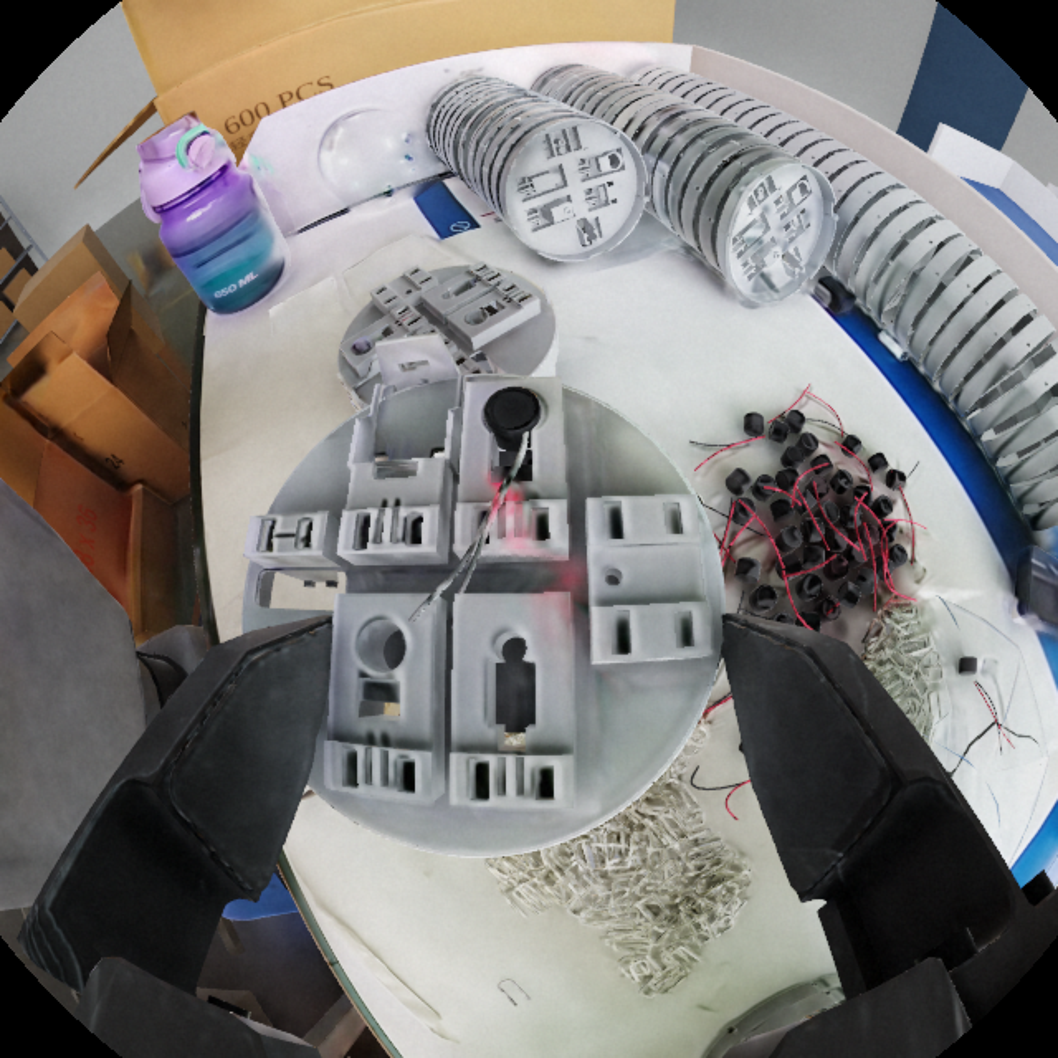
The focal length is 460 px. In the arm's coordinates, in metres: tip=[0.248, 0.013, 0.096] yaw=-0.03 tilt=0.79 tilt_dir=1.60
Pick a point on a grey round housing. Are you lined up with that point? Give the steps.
Grey round housing: pixel (562, 151)
Spot straight below the gripper: (544, 674)
Error right in the image ≈ 0.019 m
Error up in the image ≈ 0.301 m
Image right, in the arm's axes = (cos(yaw), sin(yaw)) = (cos(-0.03), sin(-0.03)) = (1.000, -0.030)
Image up, in the arm's axes = (-sin(yaw), cos(yaw)) = (0.030, 1.000)
Move = error right × image right + error up × image up = 0.019 × (1.000, -0.030) + 0.301 × (0.030, 1.000) = (0.028, 0.300) m
Goal = tip + move = (0.248, 0.013) + (0.028, 0.300) = (0.276, 0.313) m
Distance to move = √(0.028² + 0.300²) = 0.301 m
Lined up (within 0.02 m)? 0.301 ≥ 0.02, so no
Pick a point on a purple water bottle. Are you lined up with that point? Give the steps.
Purple water bottle: pixel (212, 225)
Spot straight below the gripper: (544, 674)
Error right in the image ≈ -0.231 m
Error up in the image ≈ 0.272 m
Image right, in the arm's axes = (cos(yaw), sin(yaw)) = (cos(-0.03), sin(-0.03)) = (1.000, -0.030)
Image up, in the arm's axes = (-sin(yaw), cos(yaw)) = (0.030, 1.000)
Move = error right × image right + error up × image up = -0.231 × (1.000, -0.030) + 0.272 × (0.030, 1.000) = (-0.223, 0.279) m
Goal = tip + move = (0.248, 0.013) + (-0.223, 0.279) = (0.025, 0.292) m
Distance to move = √((-0.223)² + 0.279²) = 0.357 m
Lined up (within 0.02 m)? 0.357 ≥ 0.02, so no
